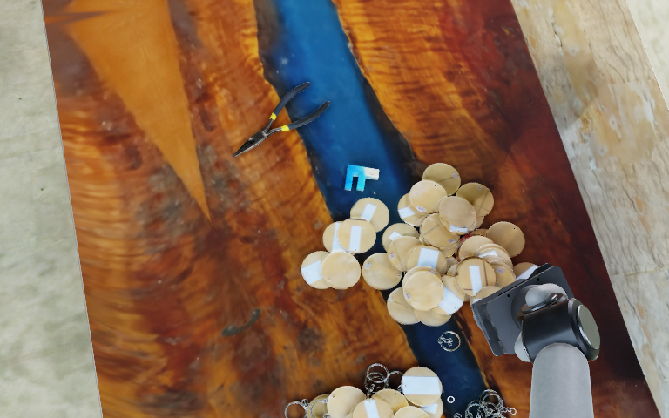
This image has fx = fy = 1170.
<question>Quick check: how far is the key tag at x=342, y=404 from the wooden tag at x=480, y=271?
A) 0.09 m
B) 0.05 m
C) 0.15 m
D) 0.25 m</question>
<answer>D</answer>
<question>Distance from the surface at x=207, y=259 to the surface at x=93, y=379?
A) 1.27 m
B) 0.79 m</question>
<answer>B</answer>
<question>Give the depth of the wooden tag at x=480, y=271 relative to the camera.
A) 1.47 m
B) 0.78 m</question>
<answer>A</answer>
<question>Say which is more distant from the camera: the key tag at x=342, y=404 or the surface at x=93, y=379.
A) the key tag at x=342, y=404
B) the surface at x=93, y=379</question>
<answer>B</answer>
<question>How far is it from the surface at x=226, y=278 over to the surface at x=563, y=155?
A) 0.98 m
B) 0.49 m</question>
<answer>B</answer>
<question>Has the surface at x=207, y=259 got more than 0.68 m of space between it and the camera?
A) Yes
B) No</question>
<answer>A</answer>
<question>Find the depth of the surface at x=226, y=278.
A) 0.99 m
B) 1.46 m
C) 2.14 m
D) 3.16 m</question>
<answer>B</answer>
